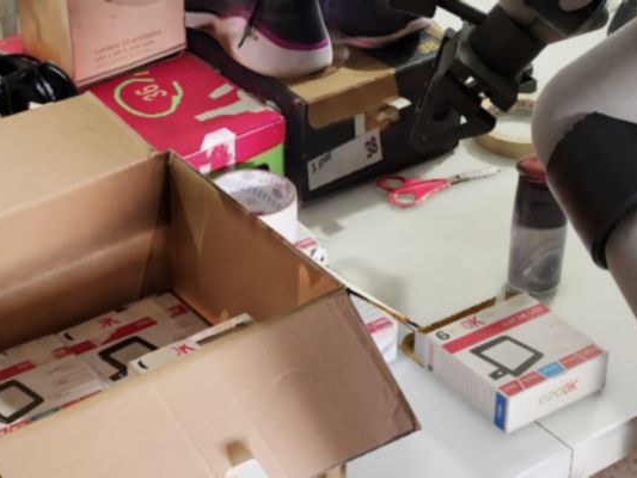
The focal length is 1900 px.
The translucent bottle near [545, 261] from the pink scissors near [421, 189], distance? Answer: 20 cm
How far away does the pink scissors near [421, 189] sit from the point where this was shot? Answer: 179 cm
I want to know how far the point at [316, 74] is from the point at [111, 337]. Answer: 39 cm
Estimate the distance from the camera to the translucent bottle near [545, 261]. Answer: 163 cm
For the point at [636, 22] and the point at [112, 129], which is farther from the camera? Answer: The point at [112, 129]
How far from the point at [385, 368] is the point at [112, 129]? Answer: 34 cm
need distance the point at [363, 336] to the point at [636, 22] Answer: 35 cm
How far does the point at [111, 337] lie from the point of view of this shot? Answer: 147 cm
